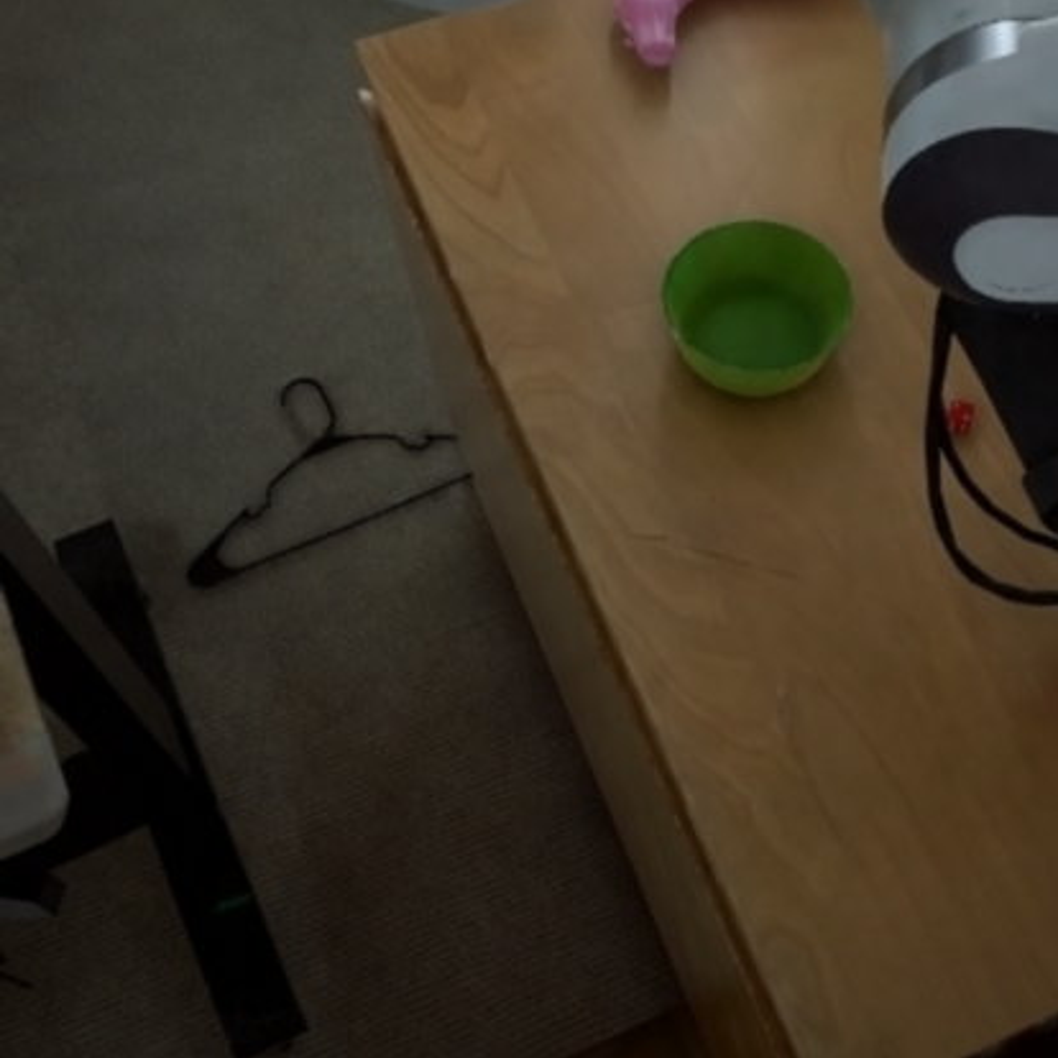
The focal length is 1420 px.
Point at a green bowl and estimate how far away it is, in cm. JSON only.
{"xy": [780, 318], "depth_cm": 94.3}
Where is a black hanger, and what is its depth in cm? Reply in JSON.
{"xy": [210, 576], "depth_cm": 169.1}
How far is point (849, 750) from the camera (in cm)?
80.2
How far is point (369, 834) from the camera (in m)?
1.55
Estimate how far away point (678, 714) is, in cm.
81.1
